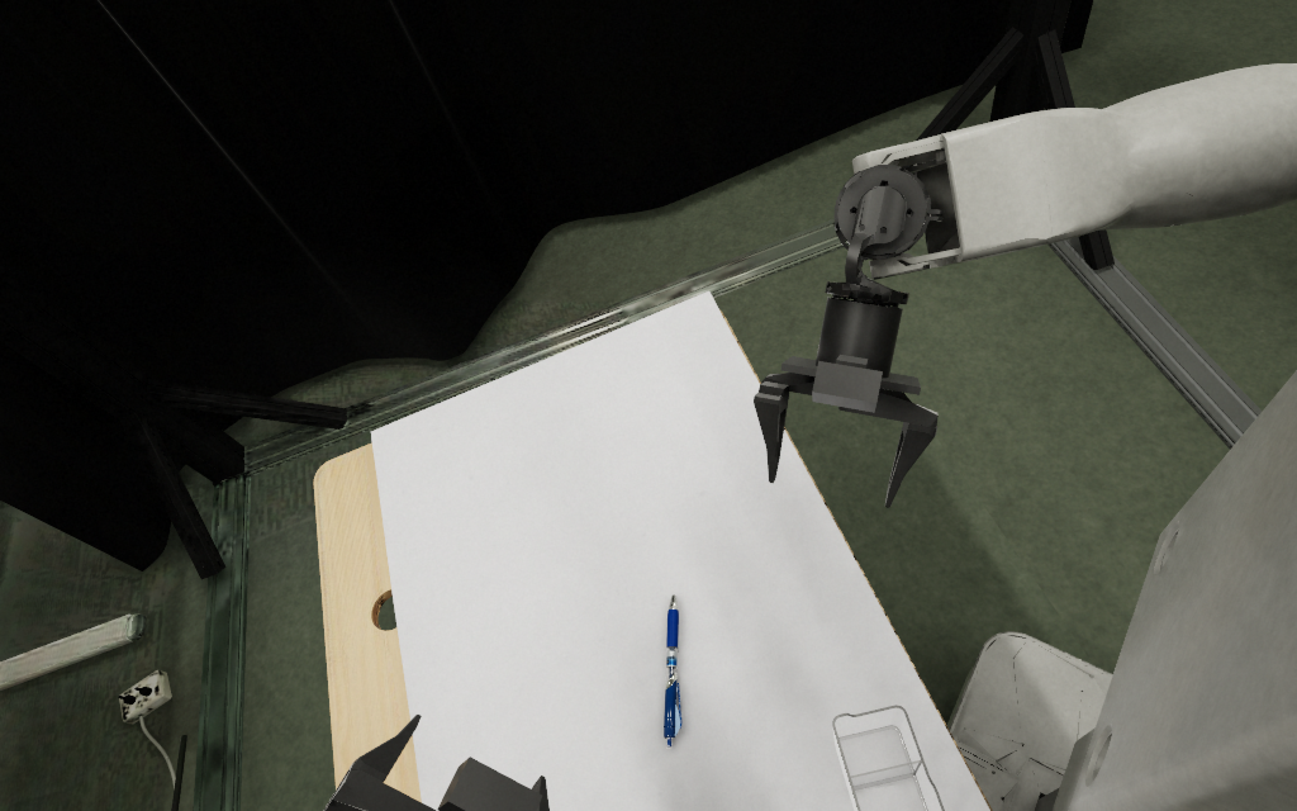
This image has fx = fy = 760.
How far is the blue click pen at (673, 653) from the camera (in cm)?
73.9
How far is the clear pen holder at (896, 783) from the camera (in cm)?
60.8
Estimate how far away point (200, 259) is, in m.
1.614
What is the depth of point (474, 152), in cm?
173.8
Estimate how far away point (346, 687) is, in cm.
85.7
